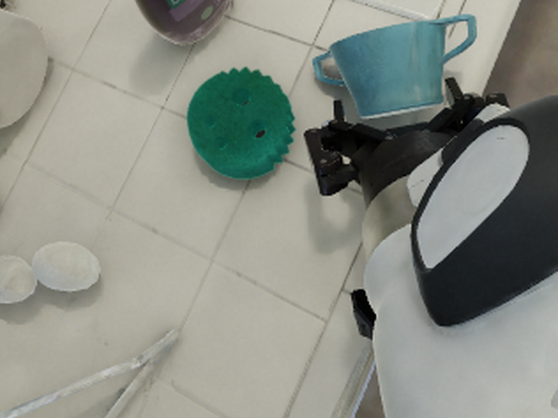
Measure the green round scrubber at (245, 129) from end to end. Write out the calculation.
True size ~ 10.1 cm
Opposite edges: (212, 76), (271, 171)
Size in the image = sqrt((271 - 212)**2 + (171 - 76)**2) = 112 px
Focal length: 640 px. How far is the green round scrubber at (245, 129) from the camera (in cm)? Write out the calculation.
Distance from the camera = focal length * true size / size in the image = 640 * 10.1 / 112 = 57.7 cm
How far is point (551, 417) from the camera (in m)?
0.226
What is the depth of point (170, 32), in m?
0.594
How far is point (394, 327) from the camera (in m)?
0.295
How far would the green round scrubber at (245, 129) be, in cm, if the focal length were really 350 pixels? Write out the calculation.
Distance from the camera = focal length * true size / size in the image = 350 * 10.1 / 112 = 31.6 cm
